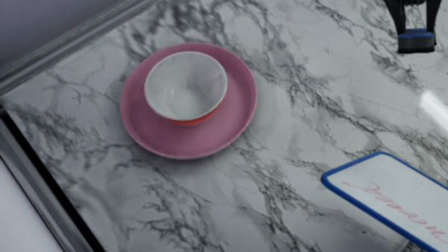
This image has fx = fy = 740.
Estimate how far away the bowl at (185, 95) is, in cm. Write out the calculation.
Actual size ≈ 11.6 cm
Edges: (144, 88), (226, 88)
Size in the image = 226 − 144 = 82 px
Depth = focal length × actual size ÷ size in the image = 740 × 11.6 ÷ 82 = 104.7 cm
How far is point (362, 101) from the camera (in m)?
1.100
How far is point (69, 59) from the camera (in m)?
1.161
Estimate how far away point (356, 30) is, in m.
1.172
